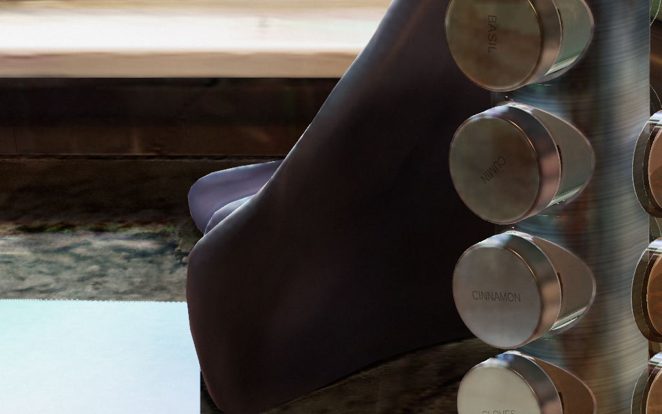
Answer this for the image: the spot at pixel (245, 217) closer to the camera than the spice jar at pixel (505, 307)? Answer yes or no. no
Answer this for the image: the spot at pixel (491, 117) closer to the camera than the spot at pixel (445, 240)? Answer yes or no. yes
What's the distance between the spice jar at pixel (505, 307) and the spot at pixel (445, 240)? 7.7 inches
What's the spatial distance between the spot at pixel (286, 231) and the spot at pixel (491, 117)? 7.8 inches
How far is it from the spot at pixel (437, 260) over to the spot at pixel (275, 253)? 3.6 inches
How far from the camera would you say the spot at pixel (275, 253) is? 43.1 inches
